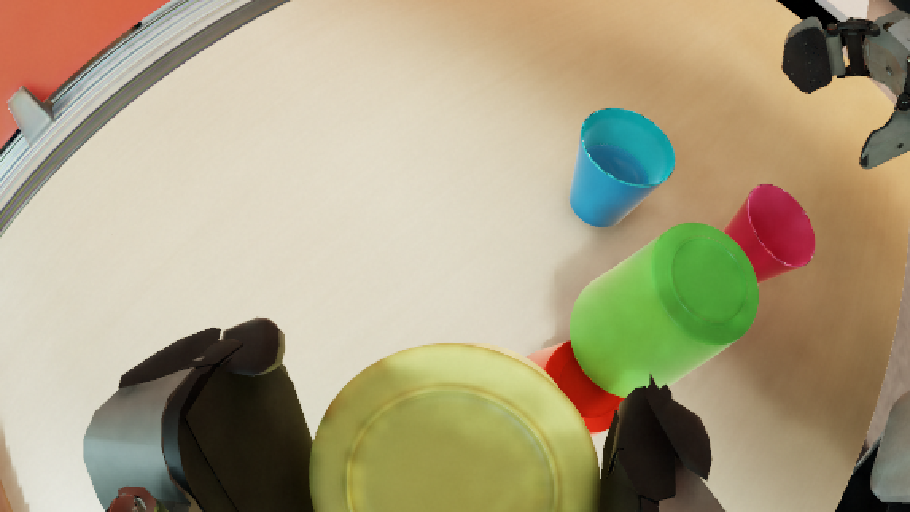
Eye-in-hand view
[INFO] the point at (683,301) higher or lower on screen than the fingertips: higher
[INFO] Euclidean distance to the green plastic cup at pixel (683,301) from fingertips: 9.9 centimeters
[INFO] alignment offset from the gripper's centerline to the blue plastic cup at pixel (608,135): 9.4 centimeters right, then 4.1 centimeters up
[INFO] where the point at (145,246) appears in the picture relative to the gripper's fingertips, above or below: above
